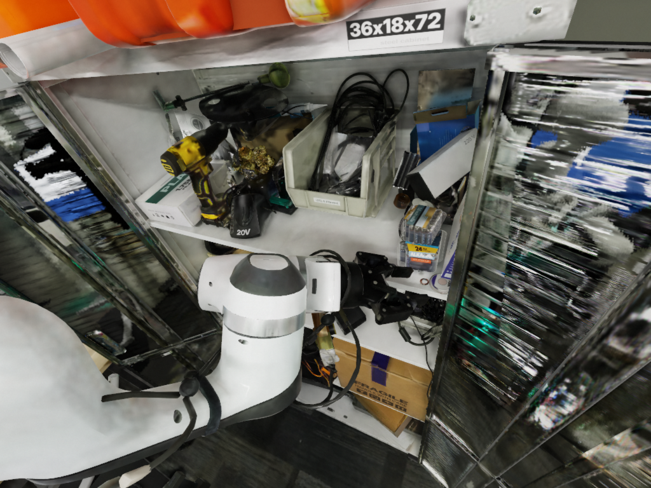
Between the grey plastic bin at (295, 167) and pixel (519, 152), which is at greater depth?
the grey plastic bin at (295, 167)

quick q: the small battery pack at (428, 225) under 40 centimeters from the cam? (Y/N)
N

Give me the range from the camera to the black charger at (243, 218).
approx. 76.1 centimeters

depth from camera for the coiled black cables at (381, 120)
approx. 72.6 centimeters

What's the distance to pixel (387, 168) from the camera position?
approx. 77.4 centimeters

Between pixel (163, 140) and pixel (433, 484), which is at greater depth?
pixel (433, 484)

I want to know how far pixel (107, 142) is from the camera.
approx. 77.1 centimeters

